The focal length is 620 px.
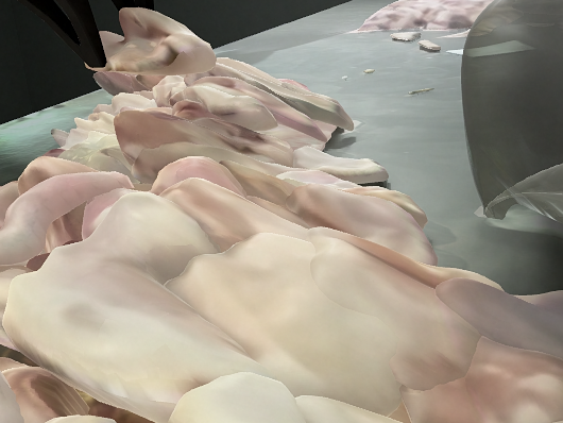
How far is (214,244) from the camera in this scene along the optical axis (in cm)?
20.1

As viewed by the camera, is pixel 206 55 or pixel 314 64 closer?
pixel 206 55

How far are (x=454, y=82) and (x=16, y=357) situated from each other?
2.005 feet

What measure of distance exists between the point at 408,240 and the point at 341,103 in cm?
39.9

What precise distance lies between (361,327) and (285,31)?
1.237 m

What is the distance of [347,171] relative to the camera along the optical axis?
0.401m

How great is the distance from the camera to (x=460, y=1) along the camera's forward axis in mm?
1270

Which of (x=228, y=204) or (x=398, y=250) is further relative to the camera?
(x=398, y=250)

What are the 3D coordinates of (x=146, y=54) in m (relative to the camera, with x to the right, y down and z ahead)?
(-0.070, -0.081, 0.321)

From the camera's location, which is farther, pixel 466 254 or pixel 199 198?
pixel 466 254

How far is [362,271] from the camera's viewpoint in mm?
192

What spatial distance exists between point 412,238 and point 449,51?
0.741 meters

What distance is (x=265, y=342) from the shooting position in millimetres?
172

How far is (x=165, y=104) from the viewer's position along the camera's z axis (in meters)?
0.463

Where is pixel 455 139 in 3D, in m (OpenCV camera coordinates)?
(0.143, -0.059, 0.507)

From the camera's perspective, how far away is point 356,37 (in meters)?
1.180

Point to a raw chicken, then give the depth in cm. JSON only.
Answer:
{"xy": [142, 45], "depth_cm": 32.6}

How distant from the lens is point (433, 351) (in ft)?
0.610
